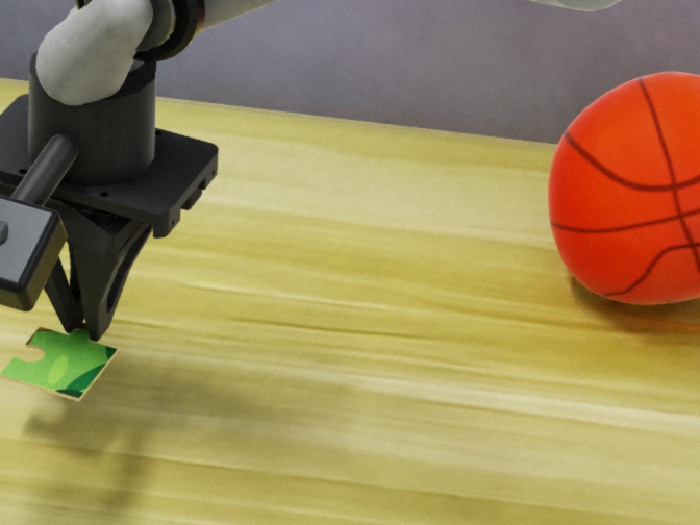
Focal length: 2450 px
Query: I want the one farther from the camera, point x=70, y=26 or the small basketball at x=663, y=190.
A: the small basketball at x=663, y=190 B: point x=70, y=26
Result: A: the small basketball at x=663, y=190
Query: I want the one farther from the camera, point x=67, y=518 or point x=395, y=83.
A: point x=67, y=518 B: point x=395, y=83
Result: B: point x=395, y=83
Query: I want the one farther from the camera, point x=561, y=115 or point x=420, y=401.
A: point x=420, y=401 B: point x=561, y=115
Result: B: point x=561, y=115
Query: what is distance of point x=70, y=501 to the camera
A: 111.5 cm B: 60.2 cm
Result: A: 111.5 cm
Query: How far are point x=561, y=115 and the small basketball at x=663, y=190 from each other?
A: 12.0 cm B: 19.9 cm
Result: B: 19.9 cm
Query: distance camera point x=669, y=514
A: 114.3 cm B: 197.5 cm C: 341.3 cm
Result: A: 114.3 cm
